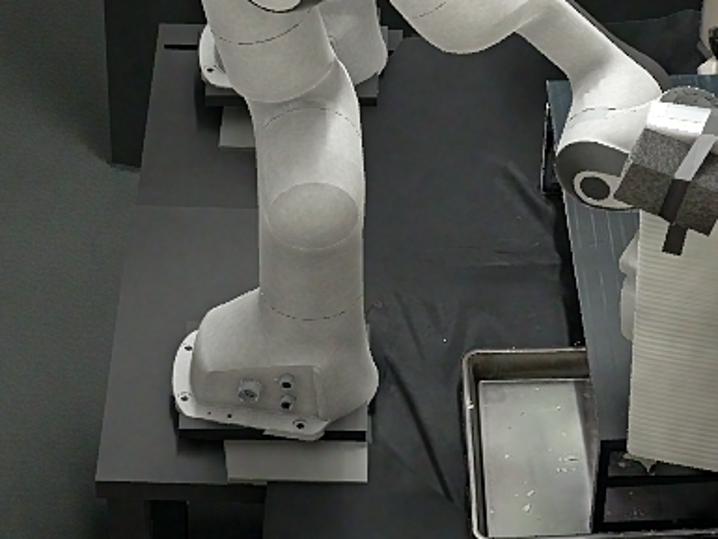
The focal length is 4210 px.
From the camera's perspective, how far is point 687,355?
4141mm

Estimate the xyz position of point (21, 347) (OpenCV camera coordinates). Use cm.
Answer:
(-46.0, 10.7, 574.0)

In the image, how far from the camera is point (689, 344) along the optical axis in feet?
13.552

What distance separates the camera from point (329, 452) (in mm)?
4542

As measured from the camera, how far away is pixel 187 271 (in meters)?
4.773

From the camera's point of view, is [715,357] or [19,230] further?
[19,230]

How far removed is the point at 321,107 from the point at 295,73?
10.7cm

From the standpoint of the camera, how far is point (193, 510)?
5.508 metres

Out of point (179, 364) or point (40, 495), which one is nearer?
point (179, 364)

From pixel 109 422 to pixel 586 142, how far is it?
702 mm

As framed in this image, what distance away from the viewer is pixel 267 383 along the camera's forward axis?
14.862 ft

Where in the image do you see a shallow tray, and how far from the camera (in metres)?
(524, 420), 4.576 metres

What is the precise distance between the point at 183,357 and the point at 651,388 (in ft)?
2.147

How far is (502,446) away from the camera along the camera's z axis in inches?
178.98

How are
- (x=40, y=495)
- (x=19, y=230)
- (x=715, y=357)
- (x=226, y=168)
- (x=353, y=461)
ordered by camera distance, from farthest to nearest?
(x=19, y=230), (x=40, y=495), (x=226, y=168), (x=353, y=461), (x=715, y=357)

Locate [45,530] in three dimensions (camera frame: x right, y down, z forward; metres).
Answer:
(-0.407, 0.339, 5.480)

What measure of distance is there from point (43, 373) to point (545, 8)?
65.67 inches

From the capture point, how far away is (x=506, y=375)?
462.3cm
